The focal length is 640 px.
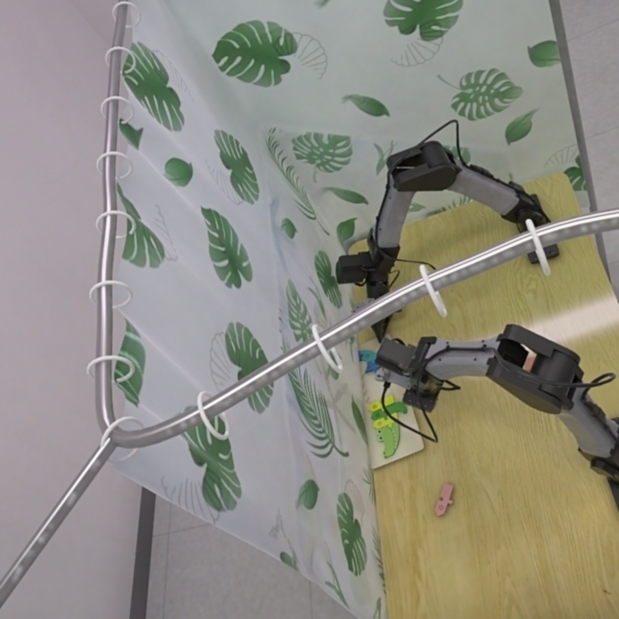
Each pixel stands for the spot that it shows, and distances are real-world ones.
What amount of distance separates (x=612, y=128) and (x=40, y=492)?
249.9cm

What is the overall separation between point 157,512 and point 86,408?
0.52m

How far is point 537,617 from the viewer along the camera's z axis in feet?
3.84

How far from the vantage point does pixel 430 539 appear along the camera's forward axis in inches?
52.25

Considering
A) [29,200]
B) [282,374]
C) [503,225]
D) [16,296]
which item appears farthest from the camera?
[29,200]

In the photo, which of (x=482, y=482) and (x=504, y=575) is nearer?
(x=504, y=575)

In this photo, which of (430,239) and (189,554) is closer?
(430,239)

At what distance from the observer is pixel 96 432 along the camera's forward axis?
2.46 metres

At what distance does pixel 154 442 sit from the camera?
55.5 cm

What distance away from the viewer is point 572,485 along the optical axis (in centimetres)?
125.6

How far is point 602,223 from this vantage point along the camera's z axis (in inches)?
18.14

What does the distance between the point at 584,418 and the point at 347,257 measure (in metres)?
0.69

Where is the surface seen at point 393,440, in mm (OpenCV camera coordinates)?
(192, 299, 1465)

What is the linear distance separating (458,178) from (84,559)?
179.3cm

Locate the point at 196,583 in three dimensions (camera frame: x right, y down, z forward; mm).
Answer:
(-416, 1005, 2362)

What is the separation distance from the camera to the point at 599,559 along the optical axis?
1.17 m

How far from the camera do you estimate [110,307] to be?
0.68 meters

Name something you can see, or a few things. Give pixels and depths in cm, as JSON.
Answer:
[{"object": "wooden crocodile puzzle board", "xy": [371, 389], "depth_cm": 156.6}]
